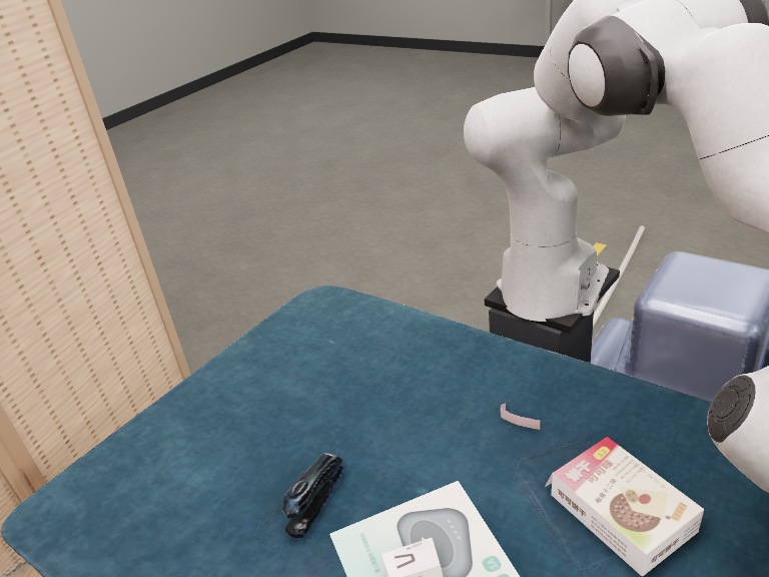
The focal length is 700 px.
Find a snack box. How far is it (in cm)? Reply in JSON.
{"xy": [607, 499], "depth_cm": 84.2}
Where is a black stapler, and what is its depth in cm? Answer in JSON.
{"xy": [310, 492], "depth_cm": 89.4}
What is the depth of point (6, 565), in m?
1.368
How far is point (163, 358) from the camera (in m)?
1.721
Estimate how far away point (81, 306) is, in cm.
146.6
